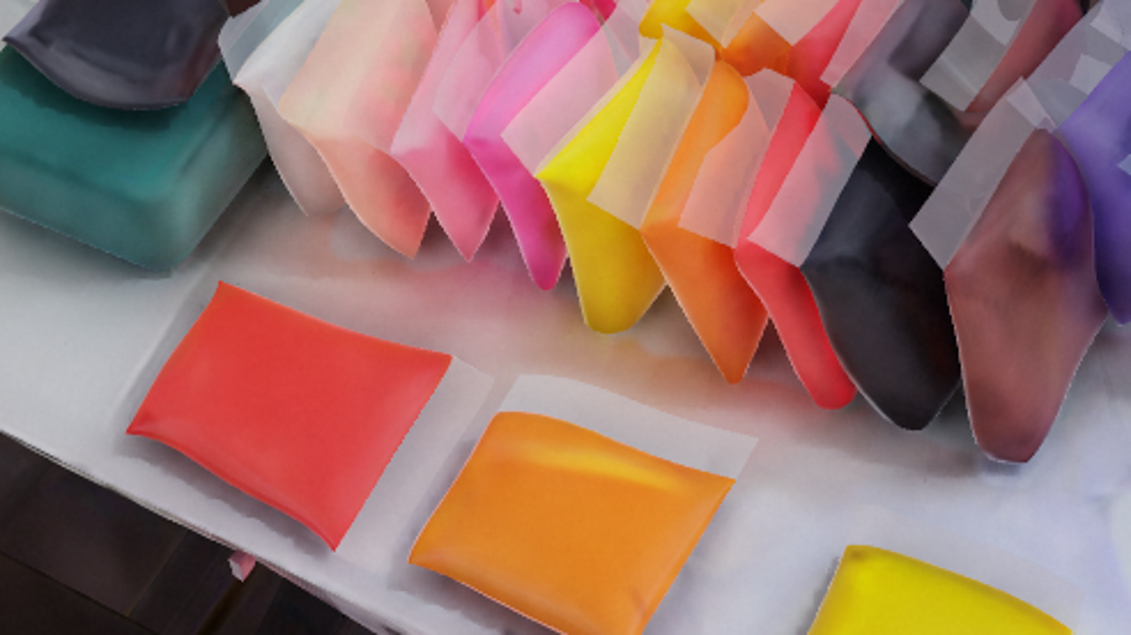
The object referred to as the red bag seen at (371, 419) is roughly 7.1 cm long.
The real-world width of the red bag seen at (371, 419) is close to 4.8 cm.
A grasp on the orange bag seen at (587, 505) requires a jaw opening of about 5.6 cm.
